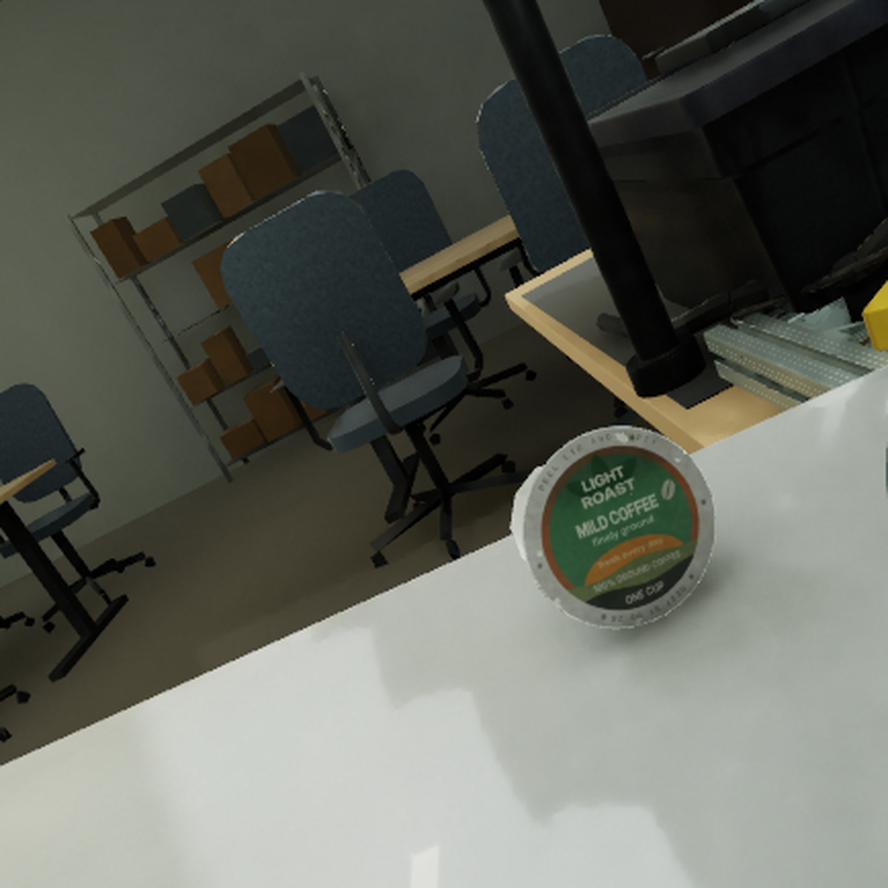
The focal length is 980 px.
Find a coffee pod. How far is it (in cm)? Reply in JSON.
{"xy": [598, 520], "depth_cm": 24.4}
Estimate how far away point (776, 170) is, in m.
0.62
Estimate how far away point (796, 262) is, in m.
0.64
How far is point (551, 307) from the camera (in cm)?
130.1
